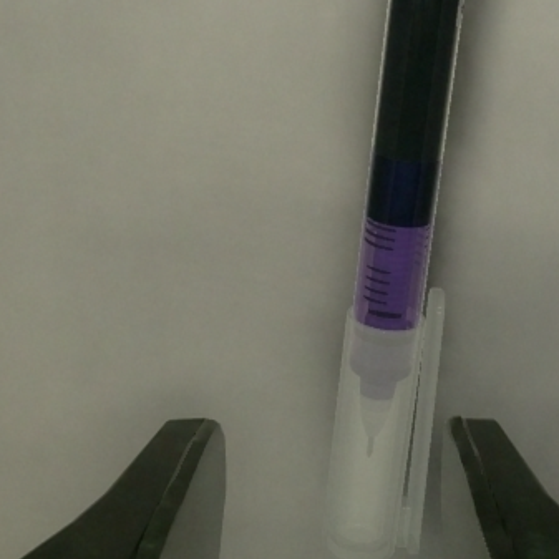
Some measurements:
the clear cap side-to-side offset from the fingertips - 4 mm to the right
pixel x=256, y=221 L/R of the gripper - left
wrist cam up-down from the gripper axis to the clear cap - 6 mm up
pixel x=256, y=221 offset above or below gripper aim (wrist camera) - 35 mm up
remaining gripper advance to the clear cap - 19 mm
